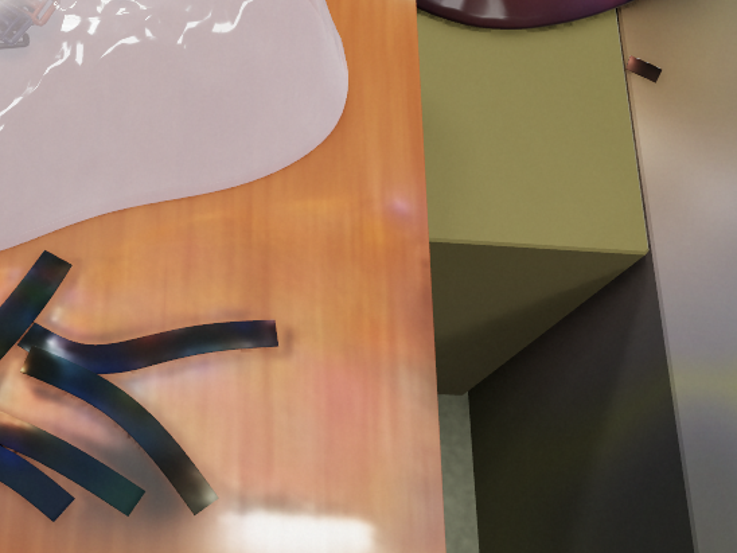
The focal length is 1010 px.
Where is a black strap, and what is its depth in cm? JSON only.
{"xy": [92, 361], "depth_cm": 67.5}
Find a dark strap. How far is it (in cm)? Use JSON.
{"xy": [84, 472], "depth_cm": 64.9}
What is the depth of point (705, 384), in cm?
97.5
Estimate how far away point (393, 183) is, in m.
0.767
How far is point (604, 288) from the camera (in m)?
1.115
